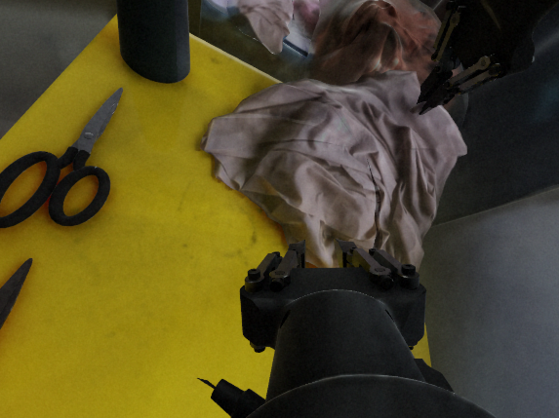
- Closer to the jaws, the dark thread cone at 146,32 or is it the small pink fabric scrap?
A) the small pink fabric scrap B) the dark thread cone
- B)
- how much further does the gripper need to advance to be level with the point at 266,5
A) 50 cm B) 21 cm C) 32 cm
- B)
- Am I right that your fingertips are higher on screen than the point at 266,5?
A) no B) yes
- A)
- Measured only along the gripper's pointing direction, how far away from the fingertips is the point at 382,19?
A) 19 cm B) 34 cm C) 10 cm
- A)
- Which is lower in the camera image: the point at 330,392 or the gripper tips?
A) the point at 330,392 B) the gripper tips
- A)
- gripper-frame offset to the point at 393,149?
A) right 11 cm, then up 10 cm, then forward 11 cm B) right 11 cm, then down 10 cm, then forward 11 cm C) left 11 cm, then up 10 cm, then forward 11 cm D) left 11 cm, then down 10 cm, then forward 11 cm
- A)
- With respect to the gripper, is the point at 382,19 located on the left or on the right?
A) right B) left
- A)
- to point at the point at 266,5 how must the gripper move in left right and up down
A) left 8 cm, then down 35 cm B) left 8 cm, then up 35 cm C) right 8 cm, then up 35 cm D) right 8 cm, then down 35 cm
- B)
